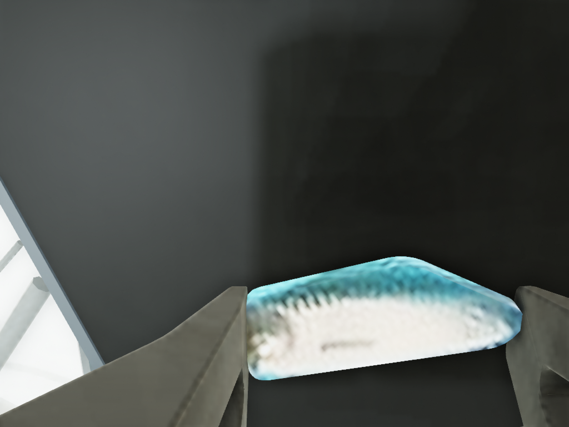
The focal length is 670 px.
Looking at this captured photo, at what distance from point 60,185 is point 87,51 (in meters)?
0.03

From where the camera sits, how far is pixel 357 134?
0.412 ft

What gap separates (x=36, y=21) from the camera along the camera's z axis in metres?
0.12

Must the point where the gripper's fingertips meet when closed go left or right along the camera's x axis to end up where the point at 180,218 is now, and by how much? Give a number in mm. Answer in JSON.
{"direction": "left", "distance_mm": 36}

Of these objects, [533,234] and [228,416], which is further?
[533,234]

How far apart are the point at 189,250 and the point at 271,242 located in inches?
0.64

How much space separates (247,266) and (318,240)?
0.01 m

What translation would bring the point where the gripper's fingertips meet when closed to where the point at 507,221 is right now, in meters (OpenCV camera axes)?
(0.027, -0.016, 0.017)

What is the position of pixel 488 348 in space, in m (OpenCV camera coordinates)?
(0.033, 0.022, 0.110)

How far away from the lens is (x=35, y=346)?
160mm

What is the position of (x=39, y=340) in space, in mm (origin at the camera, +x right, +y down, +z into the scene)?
(-58, 30, 160)

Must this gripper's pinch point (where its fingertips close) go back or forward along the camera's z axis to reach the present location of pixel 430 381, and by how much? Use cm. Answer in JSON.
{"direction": "forward", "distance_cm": 2.9}

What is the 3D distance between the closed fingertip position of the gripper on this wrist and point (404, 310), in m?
0.007

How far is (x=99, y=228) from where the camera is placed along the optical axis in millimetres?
132

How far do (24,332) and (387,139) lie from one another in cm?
9.4

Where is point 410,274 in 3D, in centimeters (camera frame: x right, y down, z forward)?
(2.0, 1.0, 10.6)

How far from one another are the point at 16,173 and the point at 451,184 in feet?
0.27

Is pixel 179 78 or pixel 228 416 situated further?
pixel 179 78

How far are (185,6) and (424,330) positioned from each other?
69 millimetres

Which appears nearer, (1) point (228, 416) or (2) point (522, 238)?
(1) point (228, 416)

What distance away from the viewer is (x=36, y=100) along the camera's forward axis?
124 millimetres

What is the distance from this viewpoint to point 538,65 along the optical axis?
4.78 inches

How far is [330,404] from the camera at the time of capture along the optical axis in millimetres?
145

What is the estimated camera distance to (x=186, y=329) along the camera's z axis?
0.264 ft

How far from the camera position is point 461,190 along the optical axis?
5.09 inches
